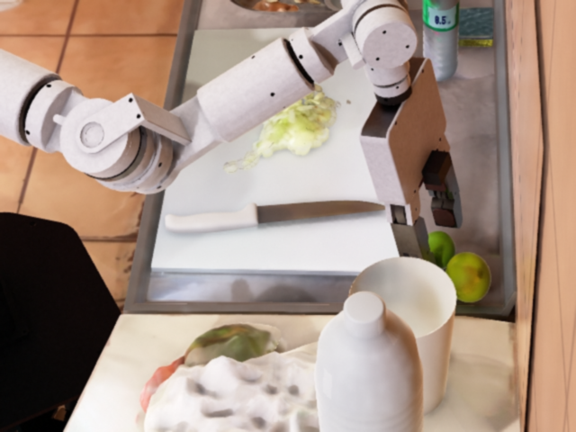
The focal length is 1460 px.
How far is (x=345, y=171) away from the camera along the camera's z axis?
2.150 metres

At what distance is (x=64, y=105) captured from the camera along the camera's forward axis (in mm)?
1693

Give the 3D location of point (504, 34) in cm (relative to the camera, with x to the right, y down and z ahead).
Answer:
(33.5, -28.1, 225.6)

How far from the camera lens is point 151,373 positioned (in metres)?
1.902

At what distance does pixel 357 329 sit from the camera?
1.519 m

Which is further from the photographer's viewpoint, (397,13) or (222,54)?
(222,54)

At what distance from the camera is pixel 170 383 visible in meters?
1.799

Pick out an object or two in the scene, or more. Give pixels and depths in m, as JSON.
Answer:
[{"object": "kitchen knife", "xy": [283, 213], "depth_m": 2.087}, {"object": "yellow green citrus fruit", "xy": [472, 280], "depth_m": 1.921}, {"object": "large bottle", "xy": [381, 373], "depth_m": 1.535}]

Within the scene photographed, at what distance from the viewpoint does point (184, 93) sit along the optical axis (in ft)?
7.533

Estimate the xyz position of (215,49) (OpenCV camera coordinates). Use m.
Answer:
(-0.117, -0.269, 2.362)

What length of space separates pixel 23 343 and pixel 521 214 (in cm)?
125.1

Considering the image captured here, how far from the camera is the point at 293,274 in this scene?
2032 millimetres

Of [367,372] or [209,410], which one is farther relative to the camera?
[209,410]

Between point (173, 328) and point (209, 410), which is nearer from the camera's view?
point (209, 410)

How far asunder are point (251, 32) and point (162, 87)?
1.251m

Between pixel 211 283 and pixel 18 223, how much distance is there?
3.369ft

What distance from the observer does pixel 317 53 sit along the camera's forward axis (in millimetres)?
1645

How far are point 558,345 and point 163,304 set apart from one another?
32.41 inches
